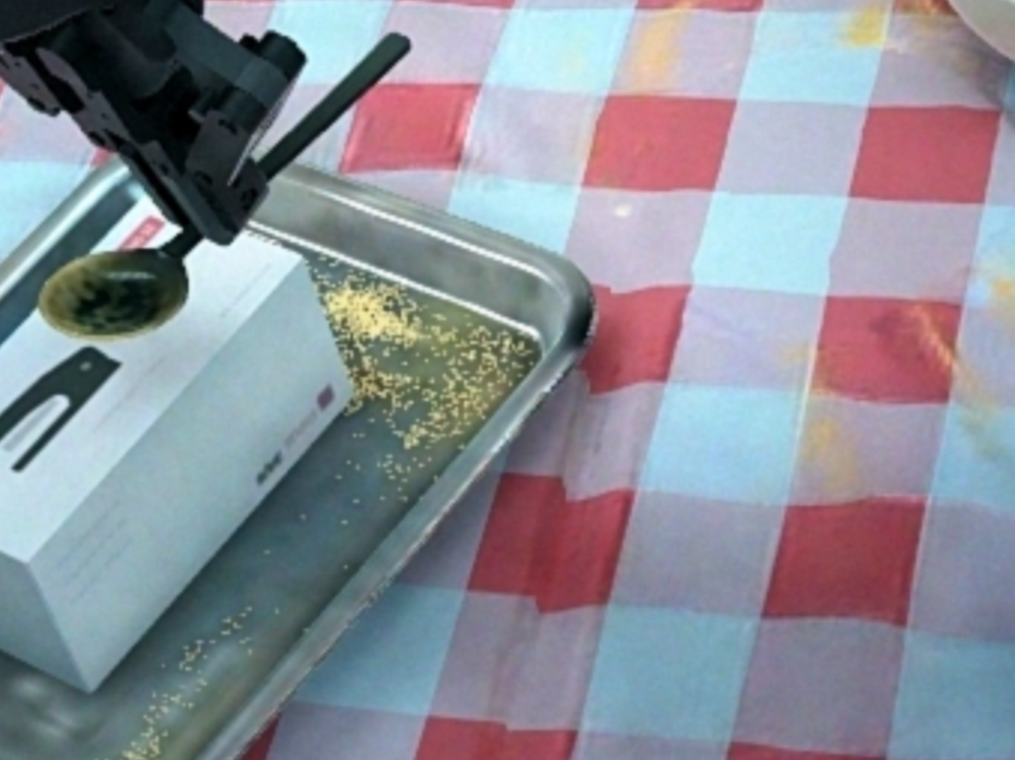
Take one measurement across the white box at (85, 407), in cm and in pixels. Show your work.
Actual span ≈ 8.3 cm
Endpoints: (6, 338), (230, 535)
Span in the image = √((230 - 6)² + (535 - 338)²) = 298 px
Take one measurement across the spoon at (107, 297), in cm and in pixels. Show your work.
Actual span ≈ 3.9 cm
Endpoints: (43, 317), (188, 273)
Span in the image = √((188 - 43)² + (317 - 273)²) = 152 px
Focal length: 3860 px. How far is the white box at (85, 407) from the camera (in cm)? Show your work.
Depth = focal length · actual span / span in the image = 3860 · 8.3 / 298 = 107.5 cm
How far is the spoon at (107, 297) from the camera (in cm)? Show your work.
Depth = focal length · actual span / span in the image = 3860 · 3.9 / 152 = 99.0 cm
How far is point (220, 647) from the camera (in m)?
1.047
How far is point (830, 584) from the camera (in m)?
1.018
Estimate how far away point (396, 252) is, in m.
1.134
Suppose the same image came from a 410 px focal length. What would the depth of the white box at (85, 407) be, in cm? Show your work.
Depth = focal length · actual span / span in the image = 410 · 8.3 / 298 = 11.4 cm
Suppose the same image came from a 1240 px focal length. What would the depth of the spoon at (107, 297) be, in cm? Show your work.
Depth = focal length · actual span / span in the image = 1240 · 3.9 / 152 = 31.8 cm
